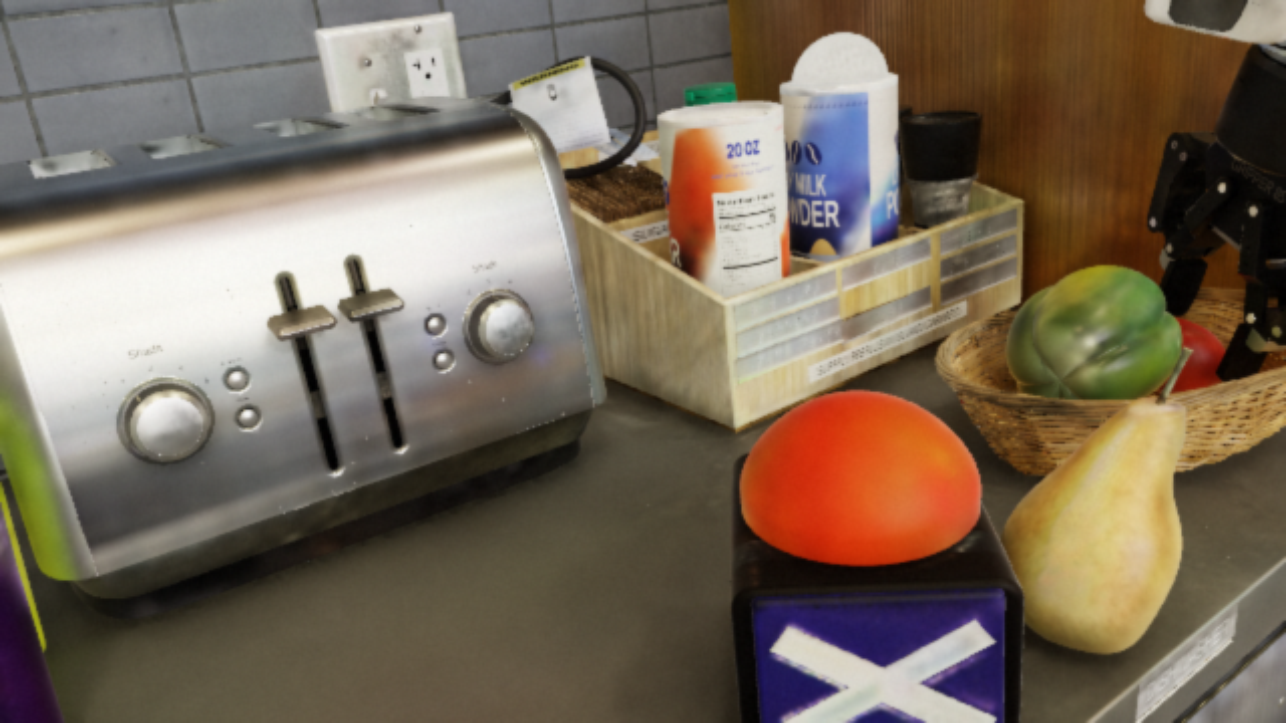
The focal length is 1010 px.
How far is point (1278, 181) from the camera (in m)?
0.505
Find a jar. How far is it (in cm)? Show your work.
Position in the image: (945, 181)
Edge pixels: (904, 172), (978, 166)
Apparent size = sqrt((978 - 904)^2 + (172 - 166)^2) = 74 px
True size: about 5.2 cm
Depth = focal length * true size / apparent size = 1010 * 5.2 / 74 = 71.0 cm
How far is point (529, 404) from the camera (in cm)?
56.4
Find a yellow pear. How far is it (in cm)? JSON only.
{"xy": [1092, 585], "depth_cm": 37.4}
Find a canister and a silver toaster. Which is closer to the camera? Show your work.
Canister: pixel (736, 233), depth: about 60.7 cm
Silver toaster: pixel (209, 378), depth: about 47.5 cm
Depths: 47.5 < 60.7
Answer: silver toaster
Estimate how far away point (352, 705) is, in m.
0.421
